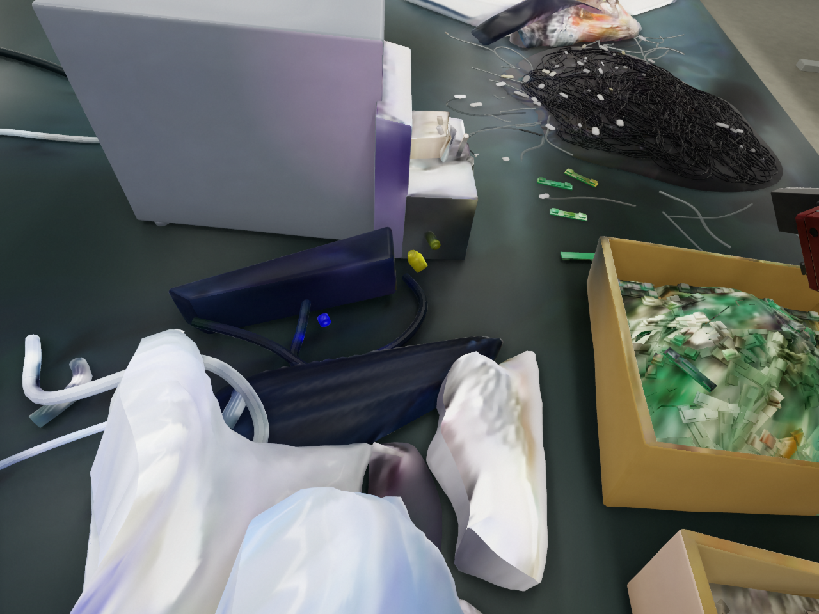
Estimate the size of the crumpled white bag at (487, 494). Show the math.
Actual size ≈ 14.6 cm
Edge pixels: (481, 355), (491, 583)
Size in pixels = √((491 - 481)² + (583 - 355)²) = 228 px
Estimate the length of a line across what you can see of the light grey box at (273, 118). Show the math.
Actual size ≈ 28.0 cm
Edge pixels: (123, 190), (410, 53)
Size in pixels = √((410 - 123)² + (190 - 53)²) = 318 px
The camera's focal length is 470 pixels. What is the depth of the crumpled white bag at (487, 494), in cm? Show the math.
Depth = focal length · actual size / size in pixels = 470 · 14.6 / 228 = 30.1 cm
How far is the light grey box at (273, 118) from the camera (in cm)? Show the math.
Depth = focal length · actual size / size in pixels = 470 · 28.0 / 318 = 41.4 cm
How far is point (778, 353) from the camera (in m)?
0.34
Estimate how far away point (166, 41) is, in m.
0.32
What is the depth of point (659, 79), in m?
0.70
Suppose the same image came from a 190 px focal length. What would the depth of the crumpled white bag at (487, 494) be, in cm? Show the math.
Depth = focal length · actual size / size in pixels = 190 · 14.6 / 228 = 12.2 cm
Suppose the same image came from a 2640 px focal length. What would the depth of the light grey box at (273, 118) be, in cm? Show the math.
Depth = focal length · actual size / size in pixels = 2640 · 28.0 / 318 = 232.5 cm
